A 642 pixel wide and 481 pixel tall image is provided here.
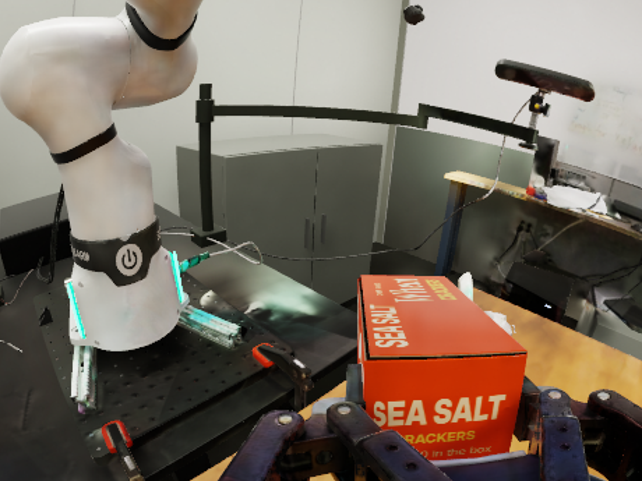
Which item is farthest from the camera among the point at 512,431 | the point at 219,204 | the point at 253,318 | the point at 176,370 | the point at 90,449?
the point at 219,204

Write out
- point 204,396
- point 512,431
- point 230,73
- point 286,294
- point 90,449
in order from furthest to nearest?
1. point 230,73
2. point 286,294
3. point 204,396
4. point 90,449
5. point 512,431

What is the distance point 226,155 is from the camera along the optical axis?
4.394ft

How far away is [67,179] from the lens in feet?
1.159

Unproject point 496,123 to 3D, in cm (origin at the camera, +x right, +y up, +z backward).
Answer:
(30.3, 21.5, -60.6)

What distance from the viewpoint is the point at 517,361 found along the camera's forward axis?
11.6 centimetres

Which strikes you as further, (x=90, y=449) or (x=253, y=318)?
(x=253, y=318)

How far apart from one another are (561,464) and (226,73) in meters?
1.910

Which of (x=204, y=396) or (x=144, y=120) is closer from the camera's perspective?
(x=204, y=396)

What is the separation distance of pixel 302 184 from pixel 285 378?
47.68 inches

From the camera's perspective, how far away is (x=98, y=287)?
40.1cm

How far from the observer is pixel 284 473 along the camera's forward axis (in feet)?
0.341

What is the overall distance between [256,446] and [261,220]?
1.450 metres

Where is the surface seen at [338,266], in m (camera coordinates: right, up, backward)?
(0.089, -0.136, -1.949)

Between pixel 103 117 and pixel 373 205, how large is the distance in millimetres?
1734

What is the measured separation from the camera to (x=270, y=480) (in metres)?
0.081

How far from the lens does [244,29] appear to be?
1.669 metres

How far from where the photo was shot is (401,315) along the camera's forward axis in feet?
0.528

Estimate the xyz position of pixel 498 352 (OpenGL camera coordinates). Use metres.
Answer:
(0.061, -0.038, -0.116)

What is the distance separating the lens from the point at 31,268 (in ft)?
2.346

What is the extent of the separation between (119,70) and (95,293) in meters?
0.252

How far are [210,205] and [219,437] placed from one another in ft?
1.907

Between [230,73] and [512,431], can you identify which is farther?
[230,73]
